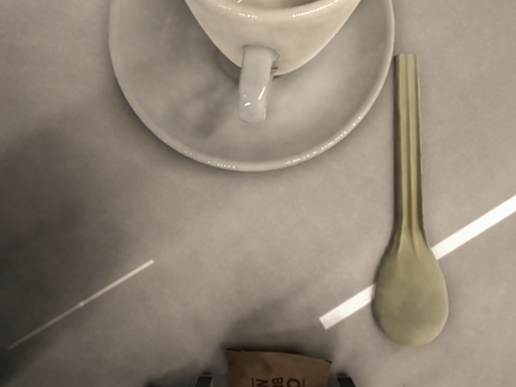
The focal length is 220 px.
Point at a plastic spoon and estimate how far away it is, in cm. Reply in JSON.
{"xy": [411, 296], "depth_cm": 10.1}
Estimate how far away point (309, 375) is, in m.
0.102
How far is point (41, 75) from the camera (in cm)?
11.4
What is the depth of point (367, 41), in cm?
9.9
